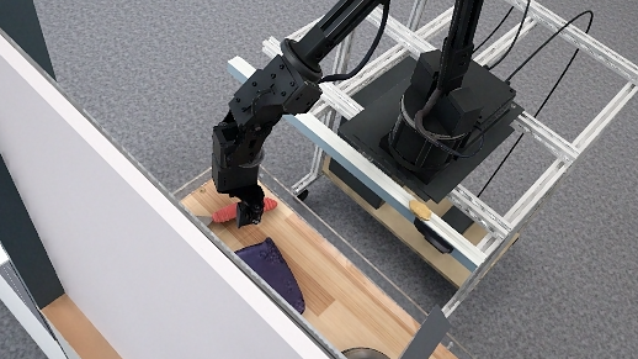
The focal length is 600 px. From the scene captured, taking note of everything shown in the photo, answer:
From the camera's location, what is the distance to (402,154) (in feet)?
2.595

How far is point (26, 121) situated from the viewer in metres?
0.339

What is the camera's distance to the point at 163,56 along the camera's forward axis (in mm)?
1712

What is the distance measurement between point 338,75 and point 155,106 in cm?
111.3

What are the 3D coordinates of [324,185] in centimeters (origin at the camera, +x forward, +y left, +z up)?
(152.9, -1.4, -1.6)

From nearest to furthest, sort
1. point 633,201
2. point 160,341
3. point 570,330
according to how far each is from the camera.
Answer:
point 160,341 < point 570,330 < point 633,201

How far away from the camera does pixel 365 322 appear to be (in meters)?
0.684

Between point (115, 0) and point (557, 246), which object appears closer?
point (557, 246)

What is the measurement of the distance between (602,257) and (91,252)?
55.94 inches

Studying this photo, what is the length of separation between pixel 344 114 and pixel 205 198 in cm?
25.2

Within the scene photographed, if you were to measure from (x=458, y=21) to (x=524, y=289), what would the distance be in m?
0.978

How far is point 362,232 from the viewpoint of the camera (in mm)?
1464

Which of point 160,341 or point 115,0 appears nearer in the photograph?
point 160,341

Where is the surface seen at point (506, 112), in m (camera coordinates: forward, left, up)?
(0.871, -0.273, 0.097)

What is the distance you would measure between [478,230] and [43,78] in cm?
123.7

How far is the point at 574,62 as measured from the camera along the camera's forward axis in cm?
196.0

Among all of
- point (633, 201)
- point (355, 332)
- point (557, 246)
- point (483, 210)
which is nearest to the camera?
point (355, 332)

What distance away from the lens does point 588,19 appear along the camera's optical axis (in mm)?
2110

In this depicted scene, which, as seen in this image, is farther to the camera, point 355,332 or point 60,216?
point 355,332

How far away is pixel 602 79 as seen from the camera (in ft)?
6.330

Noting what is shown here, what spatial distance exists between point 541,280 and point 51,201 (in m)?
1.287

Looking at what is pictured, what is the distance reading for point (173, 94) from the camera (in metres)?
1.634

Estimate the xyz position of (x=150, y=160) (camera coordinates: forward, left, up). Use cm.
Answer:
(149.8, 41.8, 4.6)
